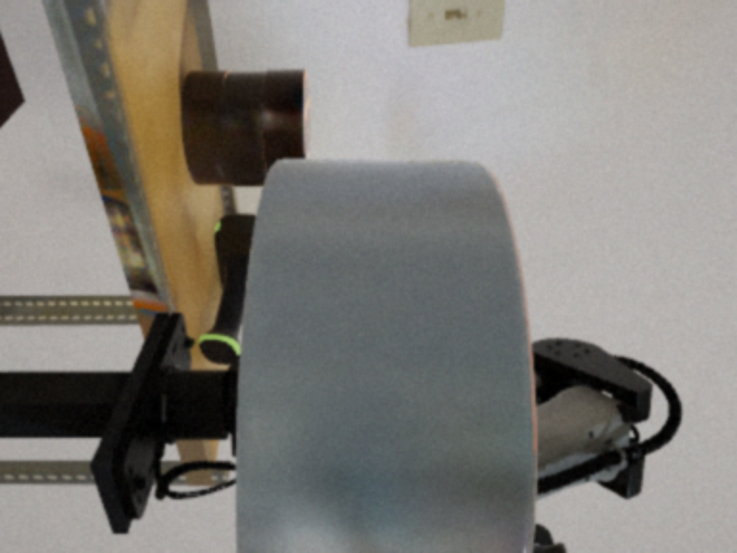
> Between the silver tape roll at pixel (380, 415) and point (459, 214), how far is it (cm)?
4.4 centimetres
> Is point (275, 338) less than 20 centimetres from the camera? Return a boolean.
true
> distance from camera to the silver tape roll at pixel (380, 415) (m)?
0.107 metres
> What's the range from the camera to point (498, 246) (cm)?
12.0 centimetres
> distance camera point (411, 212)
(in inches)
5.0 inches
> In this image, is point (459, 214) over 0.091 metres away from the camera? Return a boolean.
true
